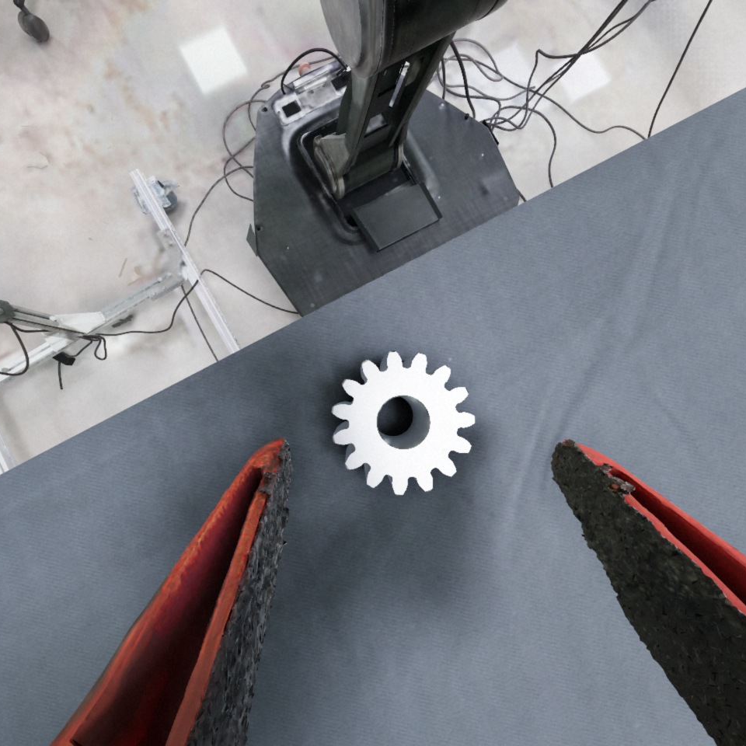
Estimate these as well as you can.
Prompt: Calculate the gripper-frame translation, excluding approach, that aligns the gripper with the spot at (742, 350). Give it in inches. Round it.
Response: You'd go 5 inches right and 1 inch up.

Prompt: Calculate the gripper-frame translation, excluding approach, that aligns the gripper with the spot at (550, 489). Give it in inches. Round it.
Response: You'd go 2 inches right and 1 inch down.

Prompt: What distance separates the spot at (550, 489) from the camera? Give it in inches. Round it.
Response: 5 inches.

